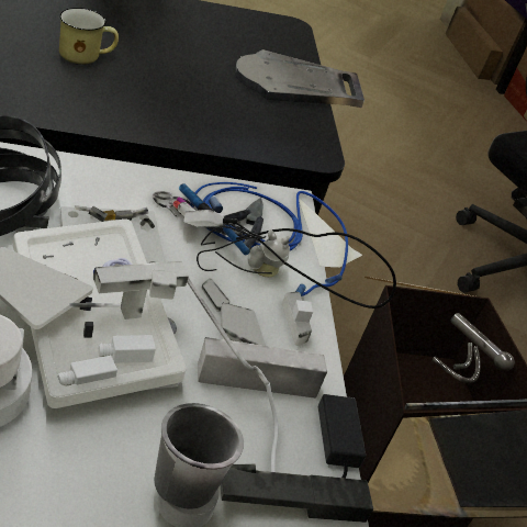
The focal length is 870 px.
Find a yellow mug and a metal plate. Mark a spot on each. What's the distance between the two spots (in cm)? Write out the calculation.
Yellow mug: at (77, 32), depth ≈ 178.9 cm
Metal plate: at (298, 83), depth ≈ 191.7 cm
Gap across the image ≈ 47.9 cm
Depth gap = 191.7 - 178.9 = 12.8 cm
Total distance = √(gap across the image² + depth gap²) = √(47.9² + 12.8²) = 49.6 cm
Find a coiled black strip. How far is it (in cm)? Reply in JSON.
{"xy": [26, 211], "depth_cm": 140.4}
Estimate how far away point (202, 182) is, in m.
1.643
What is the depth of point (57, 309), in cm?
121.6
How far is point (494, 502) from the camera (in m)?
1.443
